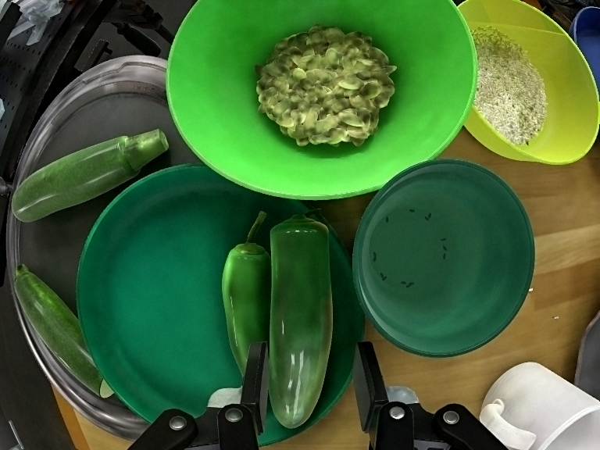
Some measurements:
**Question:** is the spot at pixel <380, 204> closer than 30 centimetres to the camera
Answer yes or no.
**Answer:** yes

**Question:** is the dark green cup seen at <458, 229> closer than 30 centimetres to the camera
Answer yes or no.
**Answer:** yes

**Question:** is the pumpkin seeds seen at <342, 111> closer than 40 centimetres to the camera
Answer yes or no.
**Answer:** yes

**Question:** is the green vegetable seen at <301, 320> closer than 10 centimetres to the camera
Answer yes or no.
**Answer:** no

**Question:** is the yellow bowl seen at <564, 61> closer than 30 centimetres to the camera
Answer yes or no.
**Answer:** yes

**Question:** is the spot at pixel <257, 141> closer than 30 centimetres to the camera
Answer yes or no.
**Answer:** yes

